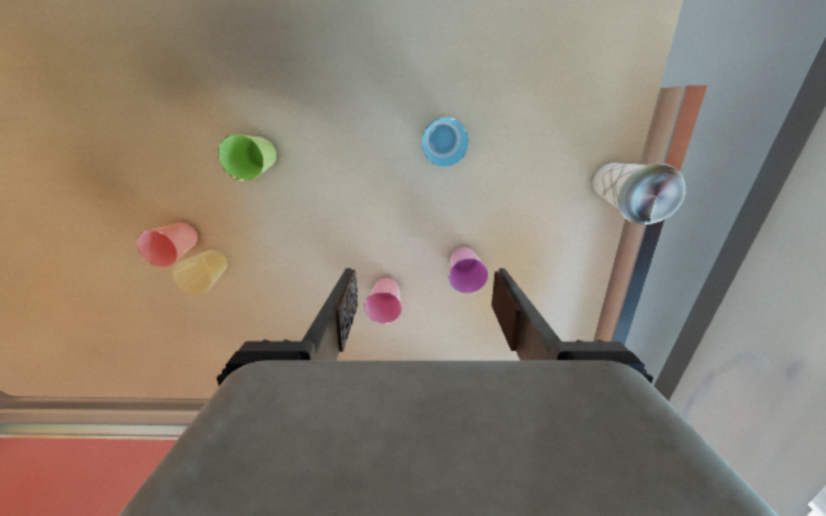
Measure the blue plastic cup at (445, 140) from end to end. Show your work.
Actual size ≈ 7.7 cm
Endpoints: (445, 117), (445, 166)
Size in pixels = 166 - 117 = 49 px
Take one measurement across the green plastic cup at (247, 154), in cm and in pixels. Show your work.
Actual size ≈ 8.3 cm
Endpoints: (247, 135), (247, 180)
Size in pixels = 180 - 135 = 45 px
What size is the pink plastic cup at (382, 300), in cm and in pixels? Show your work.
Actual size ≈ 9.4 cm
Endpoints: (382, 278), (382, 323)
Size in pixels = 323 - 278 = 45 px
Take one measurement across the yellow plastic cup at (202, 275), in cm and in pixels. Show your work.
Actual size ≈ 7.4 cm
Endpoints: (194, 256), (209, 290)
Size in pixels = sqrt((209 - 194)^2 + (290 - 256)^2) = 37 px
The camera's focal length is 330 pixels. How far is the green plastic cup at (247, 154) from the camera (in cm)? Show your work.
Depth = focal length * actual size / size in pixels = 330 * 8.3 / 45 = 60.9 cm
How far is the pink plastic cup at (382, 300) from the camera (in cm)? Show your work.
Depth = focal length * actual size / size in pixels = 330 * 9.4 / 45 = 68.9 cm
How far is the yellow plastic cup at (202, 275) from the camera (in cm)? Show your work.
Depth = focal length * actual size / size in pixels = 330 * 7.4 / 37 = 66.0 cm
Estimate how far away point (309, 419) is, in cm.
8.7
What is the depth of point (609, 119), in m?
0.587
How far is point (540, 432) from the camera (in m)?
0.083
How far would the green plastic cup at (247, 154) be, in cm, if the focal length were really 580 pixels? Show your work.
Depth = focal length * actual size / size in pixels = 580 * 8.3 / 45 = 107.0 cm
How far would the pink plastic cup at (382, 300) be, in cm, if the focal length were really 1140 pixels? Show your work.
Depth = focal length * actual size / size in pixels = 1140 * 9.4 / 45 = 238.1 cm
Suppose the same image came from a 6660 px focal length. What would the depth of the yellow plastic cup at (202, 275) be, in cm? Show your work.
Depth = focal length * actual size / size in pixels = 6660 * 7.4 / 37 = 1332.0 cm
